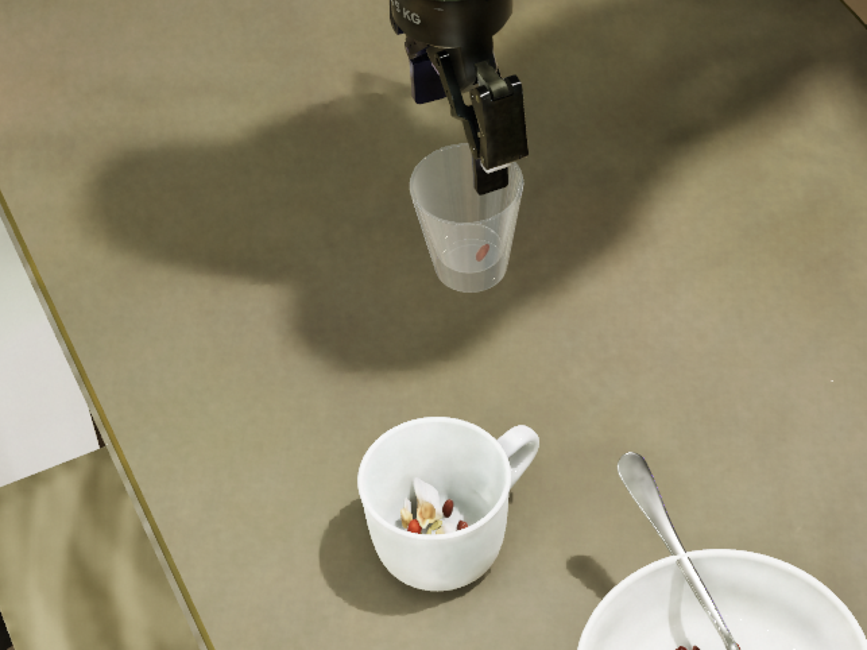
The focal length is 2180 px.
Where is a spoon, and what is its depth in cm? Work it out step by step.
Location: (637, 480)
Edge pixels: (625, 453), (676, 555)
Size in the image = sqrt((676 - 625)^2 + (555 - 453)^2) = 114 px
Actual size ≈ 6.5 cm
Distance from the camera = focal length * actual size / size in the image = 2180 * 6.5 / 114 = 124.3 cm
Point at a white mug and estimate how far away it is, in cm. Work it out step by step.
Location: (464, 478)
Edge pixels: (401, 581), (462, 420)
Size in the image = sqrt((462 - 401)^2 + (581 - 420)^2) = 172 px
Actual size ≈ 10.4 cm
Distance from the camera = focal length * actual size / size in the image = 2180 * 10.4 / 172 = 131.8 cm
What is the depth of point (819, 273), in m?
1.484
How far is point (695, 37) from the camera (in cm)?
165.1
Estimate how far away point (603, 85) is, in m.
1.624
